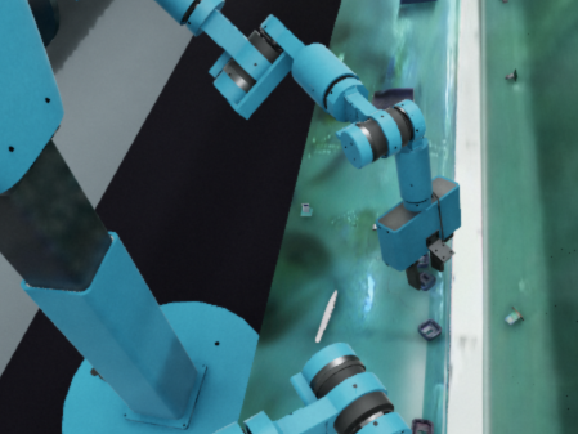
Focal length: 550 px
Looking through the camera, the spot at <45, 356> is about 184.5 centimetres away.
Depth-wise, of the spot at <442, 280> and the spot at <330, 200>, the nearer is the spot at <442, 280>.
Taking depth into account, the white rail seen at <466, 166> and the spot at <227, 53> are 53.5 centimetres apart.
Relative to the camera, the spot at <251, 274> sits at a depth of 195.6 centimetres.
